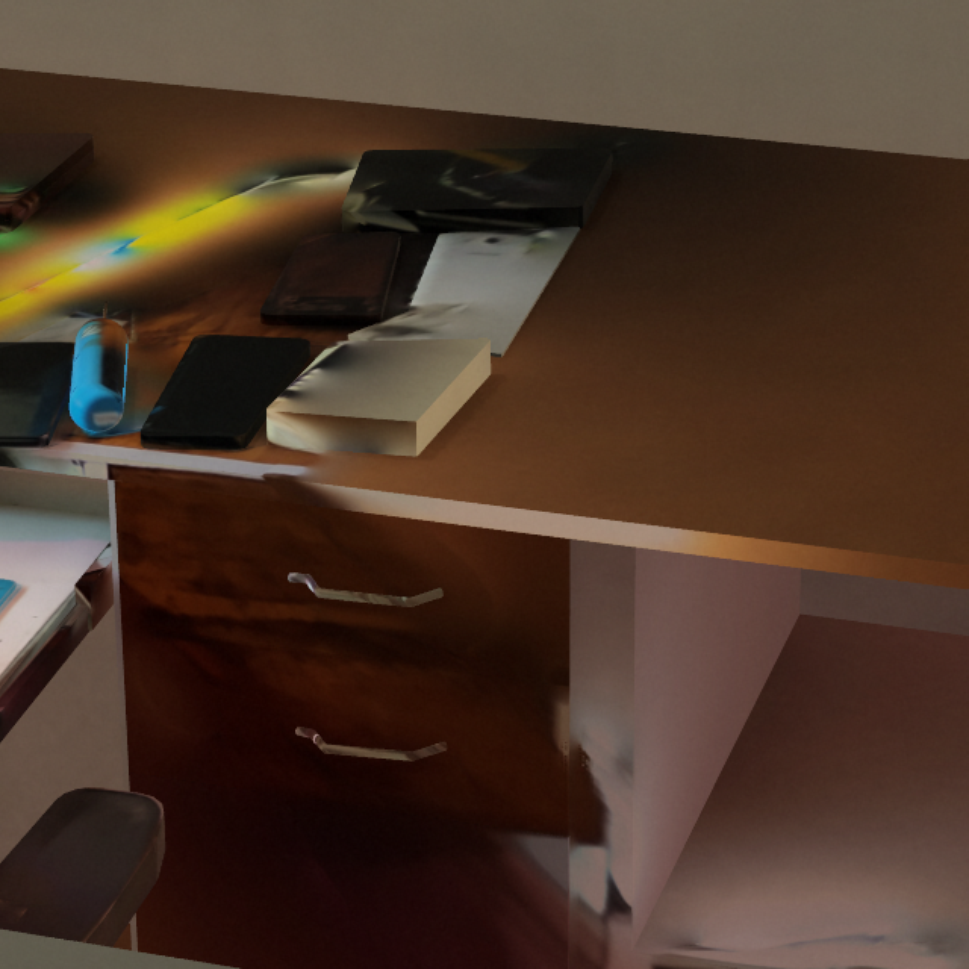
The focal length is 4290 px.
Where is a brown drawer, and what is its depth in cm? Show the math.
Pixel: (412, 567)
Edges: (118, 555), (570, 612)
Size in the image = √((570 − 118)² + (612 − 555)²) = 456 px
Actual size ≈ 33.9 cm
Depth = focal length × actual size ÷ size in the image = 4290 × 33.9 ÷ 456 = 318.9 cm
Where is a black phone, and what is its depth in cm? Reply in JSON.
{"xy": [31, 401], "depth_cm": 316.8}
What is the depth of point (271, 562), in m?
3.091
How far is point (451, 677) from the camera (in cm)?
308.0
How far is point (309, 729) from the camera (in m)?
3.136
